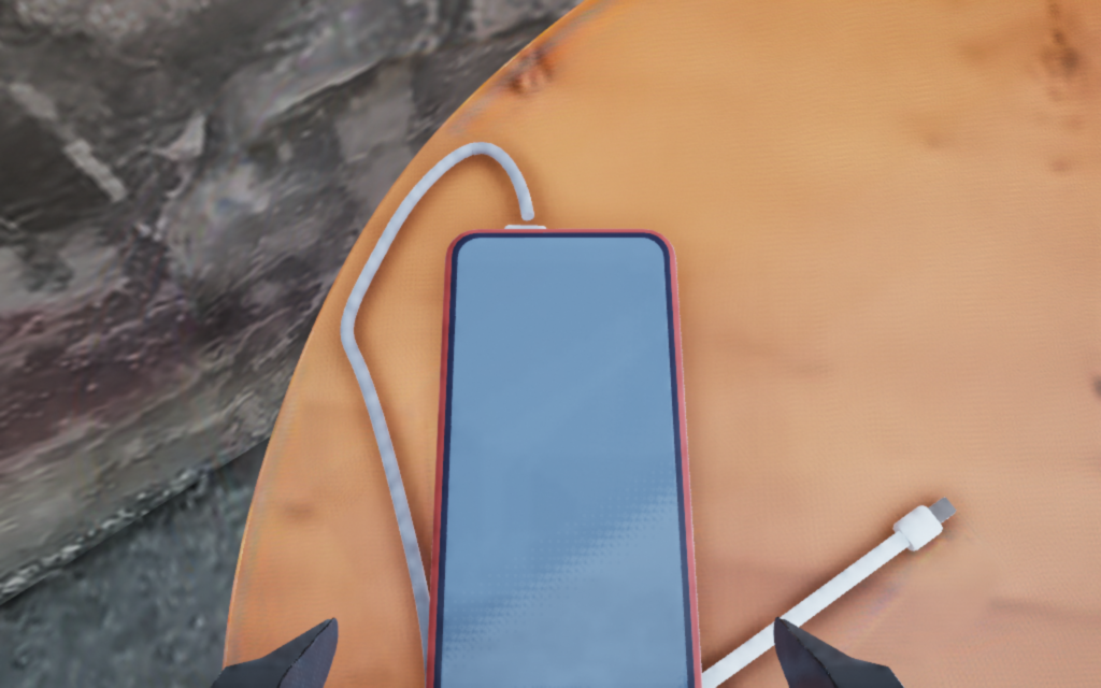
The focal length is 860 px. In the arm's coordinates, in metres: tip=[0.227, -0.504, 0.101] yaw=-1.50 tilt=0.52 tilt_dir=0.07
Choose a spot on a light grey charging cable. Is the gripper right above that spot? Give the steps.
Light grey charging cable: at (347, 325)
Going straight down, the gripper lands at: (554, 617)
Error right in the image ≈ -0.076 m
Error up in the image ≈ 0.105 m
Image right, in the arm's axes = (cos(yaw), sin(yaw)) = (cos(-1.50), sin(-1.50)) = (0.071, -0.997)
Image up, in the arm's axes = (-sin(yaw), cos(yaw)) = (0.997, 0.071)
Move = error right × image right + error up × image up = -0.076 × (0.071, -0.997) + 0.105 × (0.997, 0.071) = (0.099, 0.083) m
Goal = tip + move = (0.227, -0.504) + (0.099, 0.083) = (0.326, -0.421) m
Distance to move = √(0.099² + 0.083²) = 0.129 m
Lined up (within 0.02 m)? 0.129 ≥ 0.02, so no
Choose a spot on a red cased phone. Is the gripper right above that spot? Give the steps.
Red cased phone: at (588, 334)
Going straight down, the gripper lands at: (554, 617)
Error right in the image ≈ 0.011 m
Error up in the image ≈ 0.086 m
Image right, in the arm's axes = (cos(yaw), sin(yaw)) = (cos(-1.50), sin(-1.50)) = (0.071, -0.997)
Image up, in the arm's axes = (-sin(yaw), cos(yaw)) = (0.997, 0.071)
Move = error right × image right + error up × image up = 0.011 × (0.071, -0.997) + 0.086 × (0.997, 0.071) = (0.087, -0.005) m
Goal = tip + move = (0.227, -0.504) + (0.087, -0.005) = (0.314, -0.509) m
Distance to move = √(0.087² + (-0.005)²) = 0.087 m
Lined up (within 0.02 m)? 0.087 ≥ 0.02, so no
